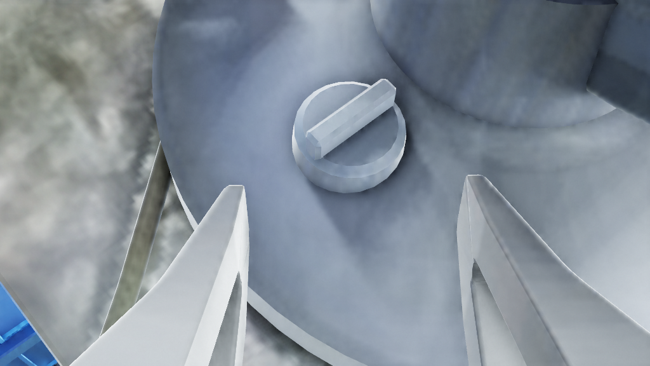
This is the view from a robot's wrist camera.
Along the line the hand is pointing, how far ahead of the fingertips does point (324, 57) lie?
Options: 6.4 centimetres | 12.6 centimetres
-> 6.4 centimetres
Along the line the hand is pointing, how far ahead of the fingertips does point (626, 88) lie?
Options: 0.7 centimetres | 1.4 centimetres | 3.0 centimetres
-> 3.0 centimetres
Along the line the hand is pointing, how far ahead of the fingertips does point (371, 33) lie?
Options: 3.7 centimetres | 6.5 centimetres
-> 6.5 centimetres
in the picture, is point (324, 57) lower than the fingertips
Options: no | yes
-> no
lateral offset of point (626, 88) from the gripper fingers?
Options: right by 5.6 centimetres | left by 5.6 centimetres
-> right by 5.6 centimetres
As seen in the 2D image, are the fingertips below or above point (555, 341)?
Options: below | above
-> above
